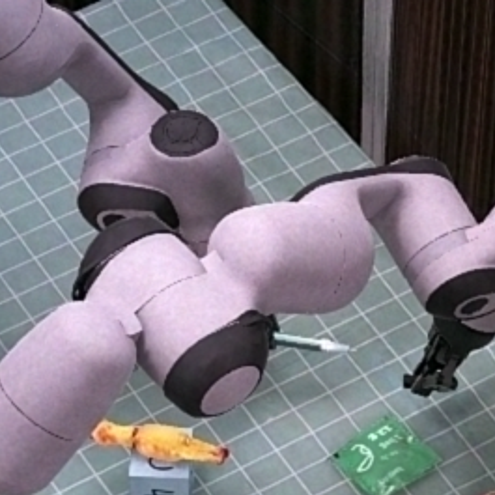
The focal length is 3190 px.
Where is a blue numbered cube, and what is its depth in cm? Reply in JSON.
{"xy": [152, 484], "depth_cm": 352.4}
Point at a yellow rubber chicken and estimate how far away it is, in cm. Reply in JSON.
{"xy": [159, 445], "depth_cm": 350.2}
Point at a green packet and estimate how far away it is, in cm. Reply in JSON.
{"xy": [404, 460], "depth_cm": 362.3}
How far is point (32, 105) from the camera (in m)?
3.912
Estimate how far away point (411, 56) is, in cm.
428.3
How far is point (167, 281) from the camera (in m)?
3.040
